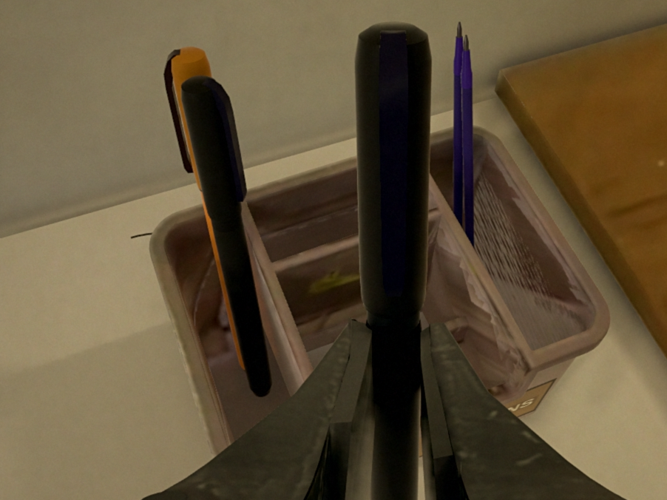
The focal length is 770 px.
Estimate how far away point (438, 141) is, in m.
0.298
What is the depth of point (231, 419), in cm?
31.6
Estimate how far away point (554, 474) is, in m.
0.080
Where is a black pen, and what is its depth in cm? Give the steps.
Position in the image: (238, 261)
Endpoints: (230, 309), (258, 304)
Size in the image = √((258 − 230)² + (309 − 304)²) = 28 px
True size ≈ 1.0 cm
Depth = focal length × true size ÷ size in the image = 770 × 1.0 ÷ 28 = 27.5 cm
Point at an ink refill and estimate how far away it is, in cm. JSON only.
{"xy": [469, 172], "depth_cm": 30.0}
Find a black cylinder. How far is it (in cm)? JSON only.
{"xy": [399, 100], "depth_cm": 11.1}
